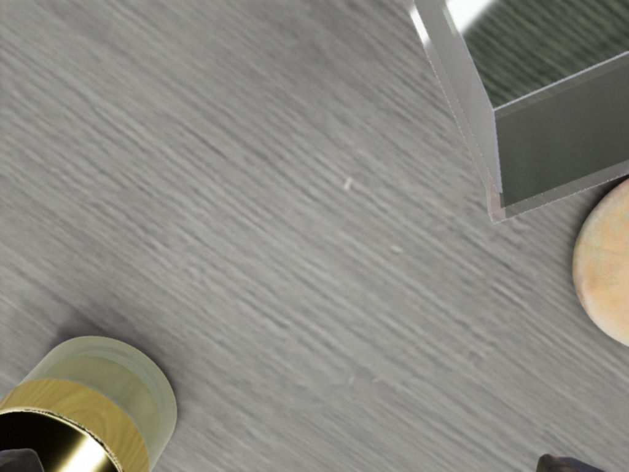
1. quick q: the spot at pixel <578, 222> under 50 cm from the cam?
Yes.
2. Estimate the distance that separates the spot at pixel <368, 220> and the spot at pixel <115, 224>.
8.4 cm.
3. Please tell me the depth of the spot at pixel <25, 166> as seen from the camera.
24.2 cm.
